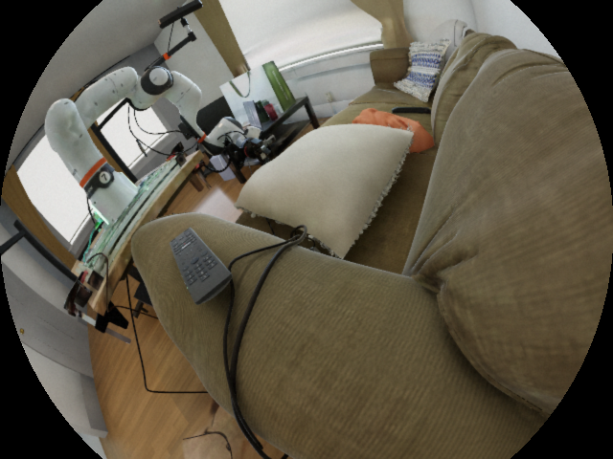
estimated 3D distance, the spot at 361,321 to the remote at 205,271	150 millimeters
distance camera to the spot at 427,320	133 millimeters
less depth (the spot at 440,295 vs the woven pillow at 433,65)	The spot at 440,295
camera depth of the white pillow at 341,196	457 millimeters
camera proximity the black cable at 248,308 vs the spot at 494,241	The spot at 494,241
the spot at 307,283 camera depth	189 millimeters
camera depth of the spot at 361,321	145 millimeters
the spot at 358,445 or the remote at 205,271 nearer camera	The spot at 358,445
